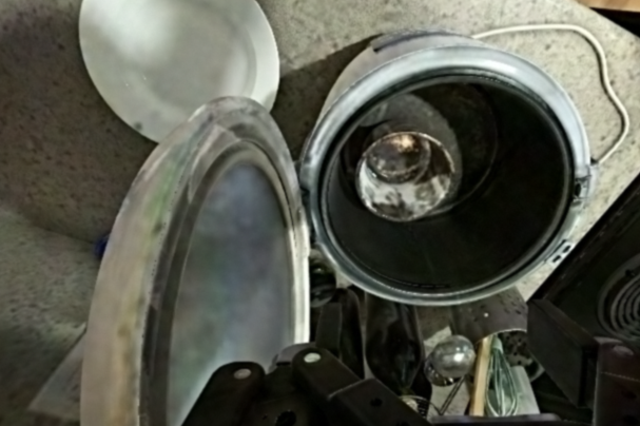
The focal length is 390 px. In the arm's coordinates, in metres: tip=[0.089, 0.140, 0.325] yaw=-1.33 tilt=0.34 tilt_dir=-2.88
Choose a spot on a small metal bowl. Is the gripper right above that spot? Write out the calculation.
Small metal bowl: at (418, 163)
Where the gripper would land: (375, 106)
Offset right in the image ≈ 0.054 m
Offset up in the image ≈ -0.073 m
Image right, in the arm's axes = (cos(yaw), sin(yaw)) = (cos(-1.33), sin(-1.33)) = (0.238, -0.971)
Image up, in the arm's axes = (-sin(yaw), cos(yaw)) = (0.971, 0.238)
Move = offset right × image right + offset up × image up = 0.054 × (0.238, -0.971) + (-0.073) × (0.971, 0.238) = (-0.058, -0.070) m
New position = tip + move = (0.089, 0.140) + (-0.058, -0.070) = (0.031, 0.070) m
Distance to move = √((-0.058)² + (-0.070)²) = 0.091 m
Lined up (within 0.02 m)? 0.091 ≥ 0.02, so no
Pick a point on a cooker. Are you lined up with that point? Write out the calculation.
Cooker: at (202, 199)
Where the gripper would land: (375, 106)
Offset right in the image ≈ -0.097 m
Offset up in the image ≈ 0.040 m, after correcting for the viewing angle (in raw pixels, the point is below the landing spot)
Image right, in the arm's axes = (cos(yaw), sin(yaw)) = (cos(-1.33), sin(-1.33)) = (0.238, -0.971)
Image up, in the arm's axes = (-sin(yaw), cos(yaw)) = (0.971, 0.238)
Move = offset right × image right + offset up × image up = -0.097 × (0.238, -0.971) + 0.040 × (0.971, 0.238) = (0.016, 0.104) m
New position = tip + move = (0.089, 0.140) + (0.016, 0.104) = (0.105, 0.244) m
Distance to move = √(0.016² + 0.104²) = 0.105 m
Lined up (within 0.02 m)? 0.105 ≥ 0.02, so no
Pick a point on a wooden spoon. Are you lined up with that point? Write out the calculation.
Wooden spoon: at (481, 362)
Where the gripper would land: (375, 106)
Offset right in the image ≈ 0.137 m
Offset up in the image ≈ -0.311 m
Image right, in the arm's axes = (cos(yaw), sin(yaw)) = (cos(-1.33), sin(-1.33)) = (0.238, -0.971)
Image up, in the arm's axes = (-sin(yaw), cos(yaw)) = (0.971, 0.238)
Move = offset right × image right + offset up × image up = 0.137 × (0.238, -0.971) + (-0.311) × (0.971, 0.238) = (-0.269, -0.207) m
New position = tip + move = (0.089, 0.140) + (-0.269, -0.207) = (-0.180, -0.067) m
Distance to move = √((-0.269)² + (-0.207)²) = 0.339 m
Lined up (within 0.02 m)? 0.339 ≥ 0.02, so no
